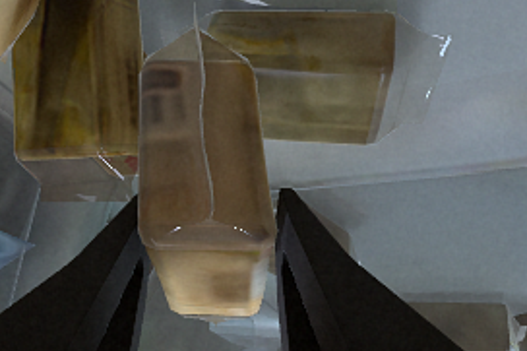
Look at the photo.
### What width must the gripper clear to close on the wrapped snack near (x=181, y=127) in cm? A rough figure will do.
3

